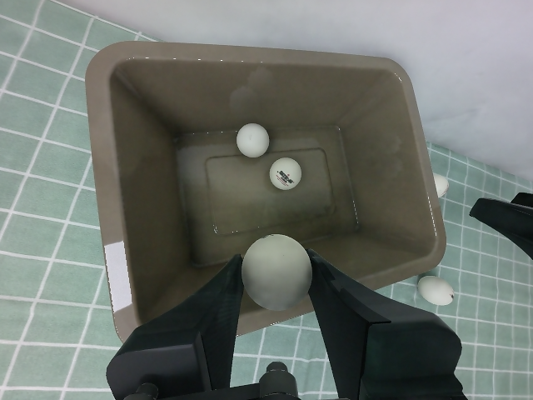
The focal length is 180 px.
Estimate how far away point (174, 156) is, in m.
0.212
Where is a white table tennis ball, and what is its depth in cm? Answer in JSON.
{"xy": [268, 283], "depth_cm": 8.2}
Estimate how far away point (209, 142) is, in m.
0.226
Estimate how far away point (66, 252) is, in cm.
18.3
